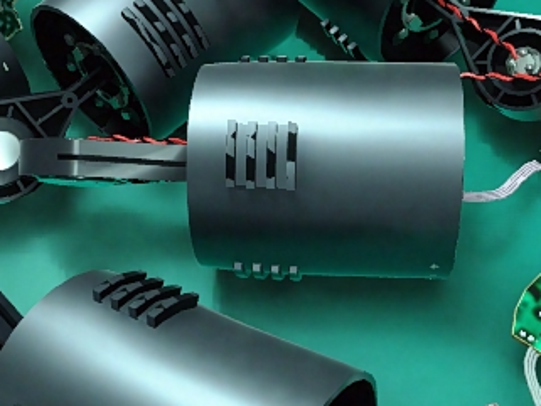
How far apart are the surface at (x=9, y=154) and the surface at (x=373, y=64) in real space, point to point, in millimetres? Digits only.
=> 105
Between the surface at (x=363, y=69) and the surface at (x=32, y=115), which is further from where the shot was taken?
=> surface at (x=32, y=115)
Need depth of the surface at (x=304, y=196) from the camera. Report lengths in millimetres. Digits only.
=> 202
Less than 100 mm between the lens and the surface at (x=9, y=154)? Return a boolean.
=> False
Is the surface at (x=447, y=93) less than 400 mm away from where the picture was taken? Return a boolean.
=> True
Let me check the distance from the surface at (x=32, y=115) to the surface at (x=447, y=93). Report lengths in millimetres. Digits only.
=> 121
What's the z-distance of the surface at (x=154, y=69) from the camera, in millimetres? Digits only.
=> 241
